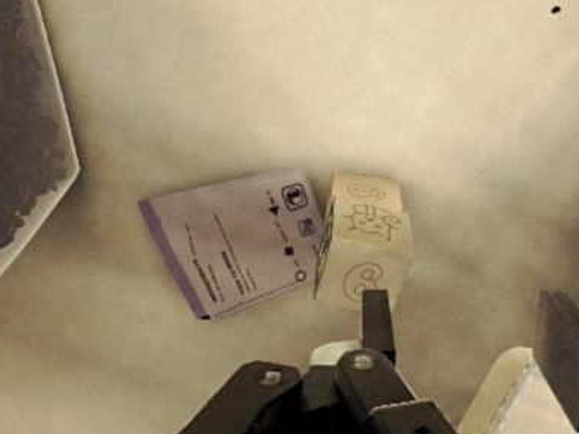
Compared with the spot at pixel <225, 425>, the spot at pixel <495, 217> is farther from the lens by 161 mm.
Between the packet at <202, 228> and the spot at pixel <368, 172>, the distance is 79 mm.
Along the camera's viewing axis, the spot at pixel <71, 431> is 360 mm out.
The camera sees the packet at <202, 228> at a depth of 274 mm.
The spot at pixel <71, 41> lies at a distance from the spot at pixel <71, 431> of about 231 mm.
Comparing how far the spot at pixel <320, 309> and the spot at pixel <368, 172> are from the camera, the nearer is the spot at pixel <368, 172>.
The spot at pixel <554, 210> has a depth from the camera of 257 mm.
